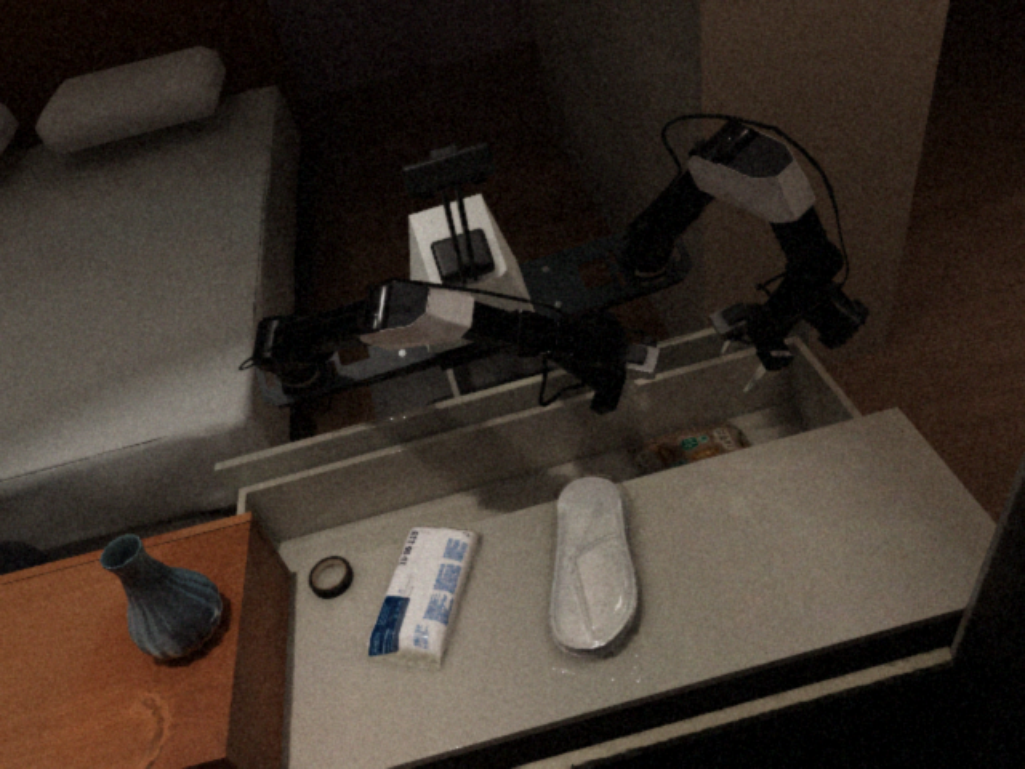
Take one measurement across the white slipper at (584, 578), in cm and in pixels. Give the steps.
True size ≈ 13.0 cm
Edges: (547, 579), (646, 577)
Apparent size = √((646 − 547)² + (579 − 577)²) = 99 px
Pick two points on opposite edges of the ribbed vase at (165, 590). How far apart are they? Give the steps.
True size ≈ 8.9 cm
Edges: (128, 606), (204, 575)
Apparent size = √((204 − 128)² + (606 − 575)²) = 82 px
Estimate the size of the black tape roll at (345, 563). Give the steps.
True size ≈ 6.4 cm
Edges: (314, 594), (347, 561)
Apparent size = √((347 − 314)² + (594 − 561)²) = 47 px
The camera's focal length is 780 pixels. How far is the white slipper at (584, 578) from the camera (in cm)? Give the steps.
Distance = focal length × true size ÷ apparent size = 780 × 13.0 ÷ 99 = 102.4 cm
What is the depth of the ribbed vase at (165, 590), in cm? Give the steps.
Distance = focal length × true size ÷ apparent size = 780 × 8.9 ÷ 82 = 84.7 cm
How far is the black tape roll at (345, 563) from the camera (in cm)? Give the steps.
Distance = focal length × true size ÷ apparent size = 780 × 6.4 ÷ 47 = 106.2 cm
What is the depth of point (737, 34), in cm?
147.1
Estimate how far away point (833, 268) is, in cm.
103.0
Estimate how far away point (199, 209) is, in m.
2.534
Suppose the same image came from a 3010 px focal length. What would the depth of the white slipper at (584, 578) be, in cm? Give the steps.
Distance = focal length × true size ÷ apparent size = 3010 × 13.0 ÷ 99 = 395.3 cm
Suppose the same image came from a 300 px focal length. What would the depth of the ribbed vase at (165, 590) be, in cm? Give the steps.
Distance = focal length × true size ÷ apparent size = 300 × 8.9 ÷ 82 = 32.6 cm
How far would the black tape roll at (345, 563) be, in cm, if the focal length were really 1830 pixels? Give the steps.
Distance = focal length × true size ÷ apparent size = 1830 × 6.4 ÷ 47 = 249.2 cm
